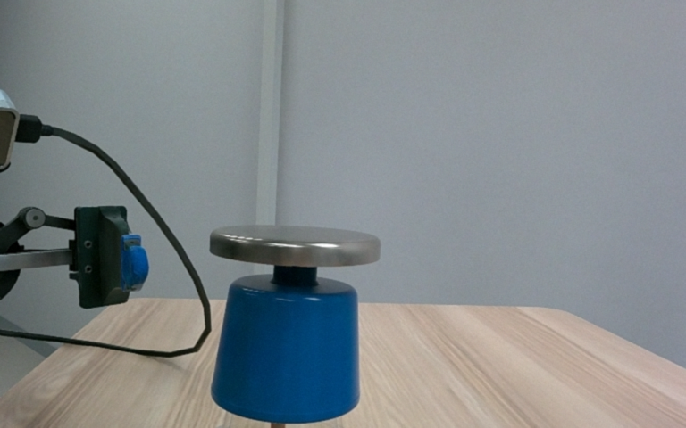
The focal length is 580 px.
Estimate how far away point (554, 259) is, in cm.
105.5
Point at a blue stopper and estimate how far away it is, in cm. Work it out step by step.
Location: (290, 323)
Edges: (288, 423), (296, 225)
Span in pixels = √((296 − 288)² + (423 − 225)²) = 198 px
Actual span ≈ 5.2 cm
Distance = focal length × actual span ÷ span in pixels = 580 × 5.2 ÷ 198 = 15.2 cm
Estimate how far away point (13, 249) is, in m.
0.349
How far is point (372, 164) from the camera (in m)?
1.336
